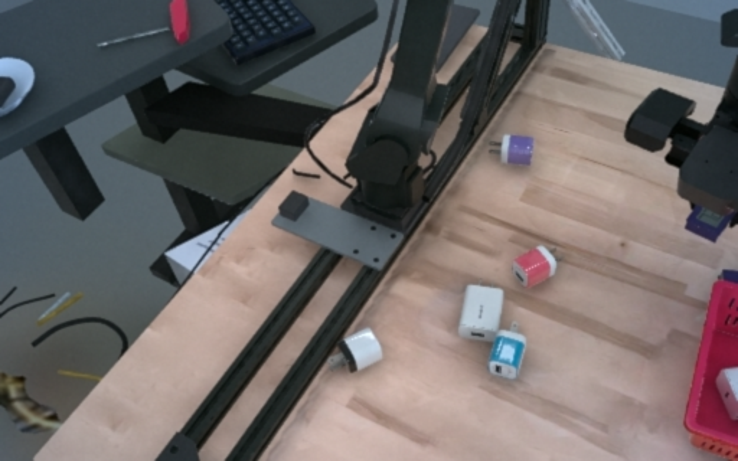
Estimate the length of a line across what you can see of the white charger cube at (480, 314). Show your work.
True size ≈ 5.5 cm
Endpoints: (476, 339), (485, 286)
Size in the image = √((485 − 476)² + (339 − 286)²) = 54 px
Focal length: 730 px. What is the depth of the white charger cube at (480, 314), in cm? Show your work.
Distance from the camera = focal length × true size / size in the image = 730 × 5.5 / 54 = 74.4 cm
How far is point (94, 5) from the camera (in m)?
1.093
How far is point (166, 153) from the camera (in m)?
1.477
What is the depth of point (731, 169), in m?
0.574
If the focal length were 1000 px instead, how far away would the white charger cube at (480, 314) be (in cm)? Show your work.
Distance from the camera = focal length × true size / size in the image = 1000 × 5.5 / 54 = 101.9 cm
